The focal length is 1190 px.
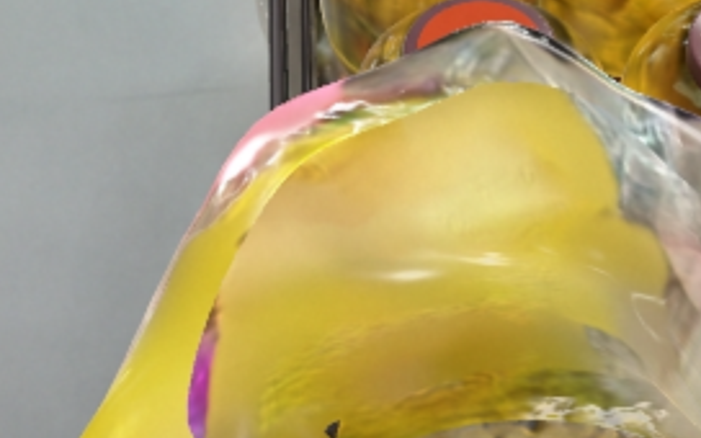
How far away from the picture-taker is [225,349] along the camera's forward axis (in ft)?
1.326

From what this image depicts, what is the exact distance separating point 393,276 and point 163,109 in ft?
4.123

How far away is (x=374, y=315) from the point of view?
426 mm

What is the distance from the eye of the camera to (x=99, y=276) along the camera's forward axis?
1483 mm

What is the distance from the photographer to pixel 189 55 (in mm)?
1669

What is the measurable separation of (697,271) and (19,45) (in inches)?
59.21

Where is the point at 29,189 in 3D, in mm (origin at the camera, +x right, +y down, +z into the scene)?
(-409, -39, 1563)

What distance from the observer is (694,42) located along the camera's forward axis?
555mm

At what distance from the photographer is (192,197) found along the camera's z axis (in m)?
1.537

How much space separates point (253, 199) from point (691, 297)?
0.428 feet

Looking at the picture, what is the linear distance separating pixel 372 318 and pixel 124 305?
1.069 metres

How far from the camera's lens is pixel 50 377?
55.65 inches

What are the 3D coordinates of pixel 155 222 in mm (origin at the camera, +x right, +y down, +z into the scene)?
(-243, 4, 1520)

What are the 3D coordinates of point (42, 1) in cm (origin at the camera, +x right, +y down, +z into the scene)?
(-44.3, -31.5, 174.7)

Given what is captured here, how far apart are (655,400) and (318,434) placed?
14.1 cm

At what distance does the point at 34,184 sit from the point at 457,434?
114.2 cm

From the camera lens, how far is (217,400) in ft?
1.342

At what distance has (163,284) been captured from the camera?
31.9 centimetres
